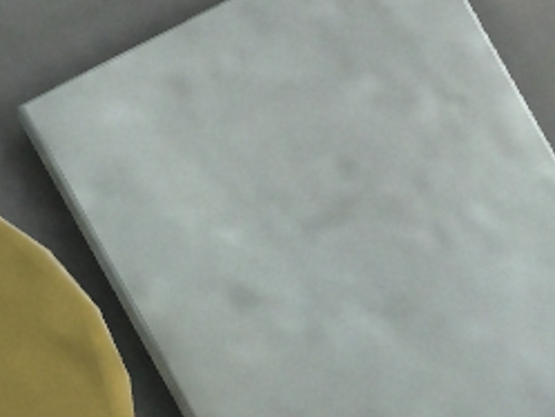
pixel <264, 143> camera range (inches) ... 19.3
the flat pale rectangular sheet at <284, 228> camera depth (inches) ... 19.0
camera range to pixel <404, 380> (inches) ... 18.6
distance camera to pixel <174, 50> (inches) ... 19.6
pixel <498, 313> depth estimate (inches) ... 18.8
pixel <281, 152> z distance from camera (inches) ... 19.3
